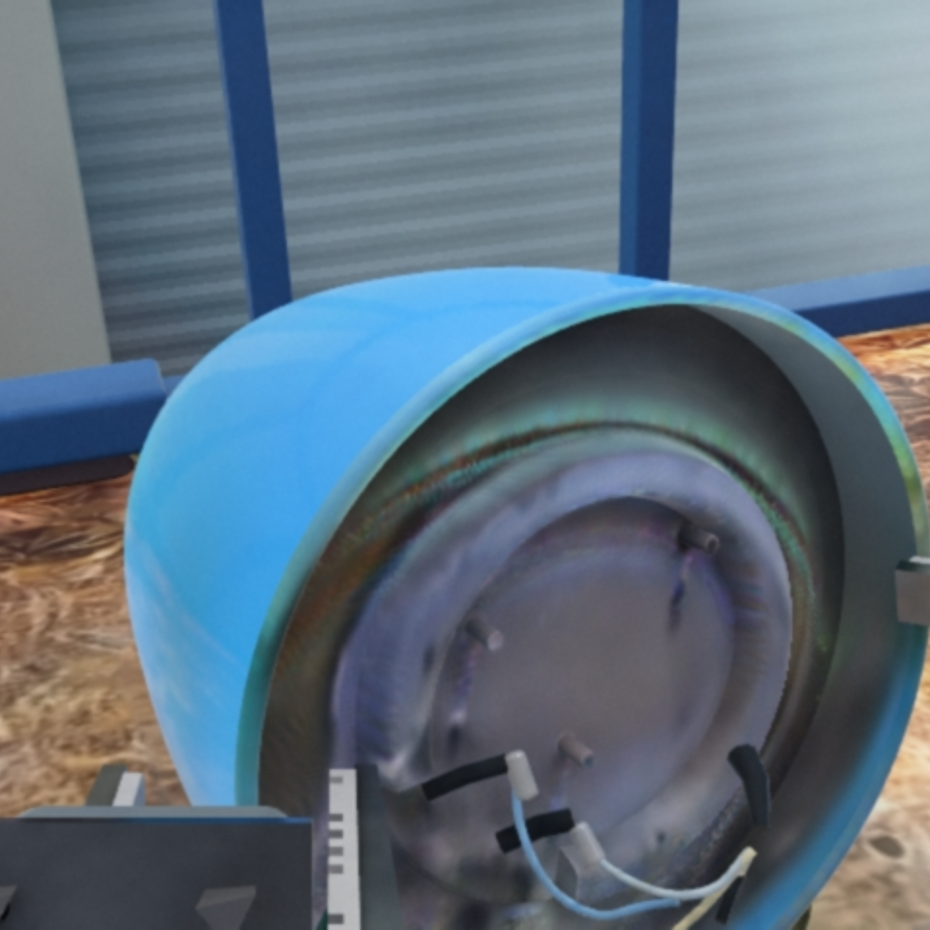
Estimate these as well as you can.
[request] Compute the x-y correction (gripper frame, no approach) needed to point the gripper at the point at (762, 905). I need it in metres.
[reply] 0.109 metres right, 0.062 metres down.
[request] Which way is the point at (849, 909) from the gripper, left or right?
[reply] Right.
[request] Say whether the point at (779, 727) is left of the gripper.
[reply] No.
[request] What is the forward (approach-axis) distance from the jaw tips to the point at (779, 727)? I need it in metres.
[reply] 0.072 metres.
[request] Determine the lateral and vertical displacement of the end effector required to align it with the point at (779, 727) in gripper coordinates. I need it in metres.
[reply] 0.115 metres right, 0.027 metres down.
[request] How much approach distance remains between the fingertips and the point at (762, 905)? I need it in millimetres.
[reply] 57 millimetres.
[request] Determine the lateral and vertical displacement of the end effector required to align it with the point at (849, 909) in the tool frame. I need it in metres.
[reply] 0.141 metres right, 0.081 metres down.
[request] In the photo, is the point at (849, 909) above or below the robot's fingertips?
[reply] Below.
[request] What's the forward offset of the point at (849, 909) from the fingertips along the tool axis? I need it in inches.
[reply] 3.2 inches.
